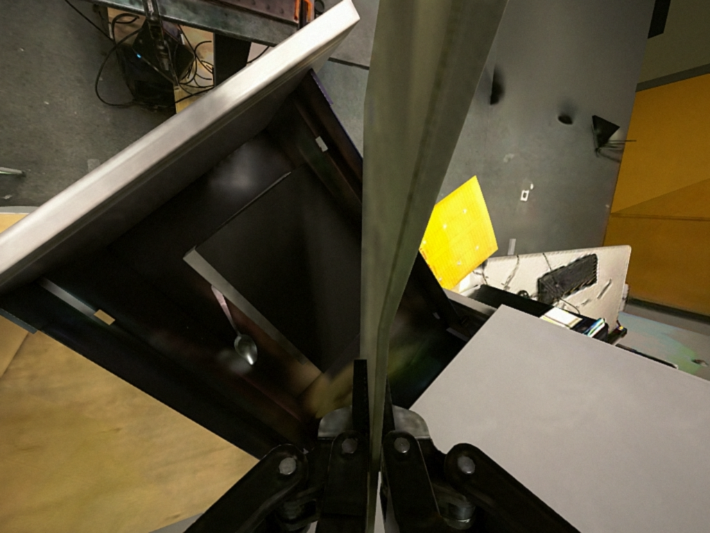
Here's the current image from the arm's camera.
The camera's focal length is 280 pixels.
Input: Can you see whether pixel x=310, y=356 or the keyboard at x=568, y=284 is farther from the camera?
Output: the keyboard at x=568, y=284
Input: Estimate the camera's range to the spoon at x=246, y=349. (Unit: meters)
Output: approximately 0.525 meters
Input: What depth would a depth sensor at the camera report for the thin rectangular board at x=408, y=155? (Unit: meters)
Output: approximately 0.029 meters
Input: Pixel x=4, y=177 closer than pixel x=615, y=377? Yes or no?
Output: no
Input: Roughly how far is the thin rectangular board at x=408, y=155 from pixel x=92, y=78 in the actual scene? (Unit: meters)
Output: approximately 1.547 meters
